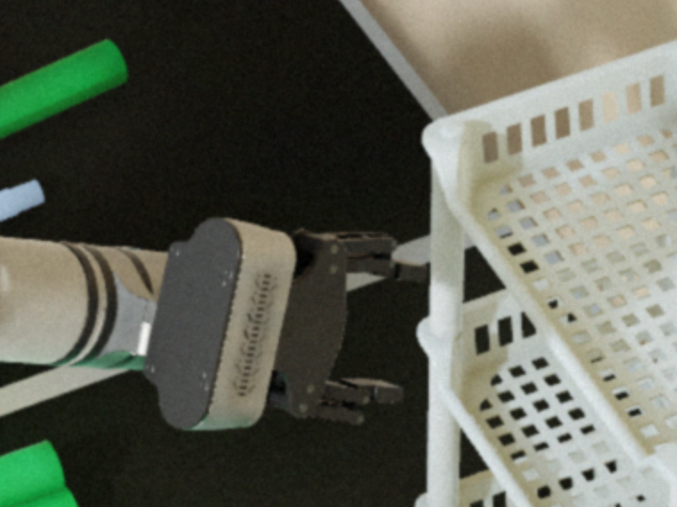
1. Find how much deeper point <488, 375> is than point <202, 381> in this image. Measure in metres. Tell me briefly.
Depth-wise, point <488, 375> exceeds point <202, 381> by 0.37 metres.
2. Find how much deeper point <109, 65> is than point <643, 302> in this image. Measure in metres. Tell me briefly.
Depth-wise, point <109, 65> exceeds point <643, 302> by 0.57 metres.
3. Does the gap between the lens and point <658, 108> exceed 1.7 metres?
yes
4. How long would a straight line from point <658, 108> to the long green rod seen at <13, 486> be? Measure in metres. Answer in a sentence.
The actual distance between point <658, 108> and the long green rod seen at <13, 486> is close to 0.45 metres.
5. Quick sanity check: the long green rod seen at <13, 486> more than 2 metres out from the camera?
yes
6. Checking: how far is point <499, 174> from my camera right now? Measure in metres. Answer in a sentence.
The estimated depth of point <499, 174> from the camera is 2.20 metres.
